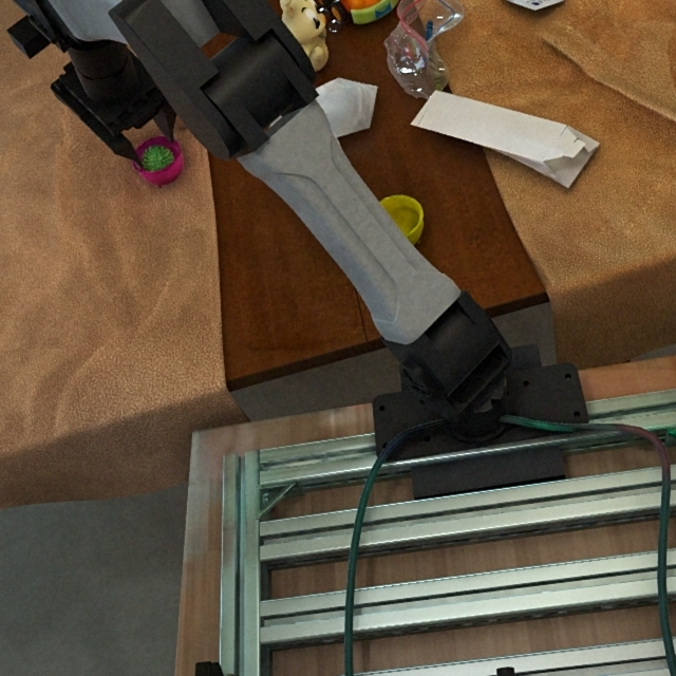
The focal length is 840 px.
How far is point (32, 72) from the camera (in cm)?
119.1
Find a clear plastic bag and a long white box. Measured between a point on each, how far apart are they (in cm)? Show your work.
Clear plastic bag: at (418, 64), depth: about 97.1 cm
Long white box: at (447, 110), depth: about 94.4 cm
Gap in the image plane: about 6.7 cm
Depth gap = 97.1 - 94.4 = 2.7 cm
Straight-line distance = sqrt(gap in the image plane^2 + depth gap^2) = sqrt(6.7^2 + 2.7^2) = 7.2 cm
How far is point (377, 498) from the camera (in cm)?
81.8
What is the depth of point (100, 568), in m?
1.600
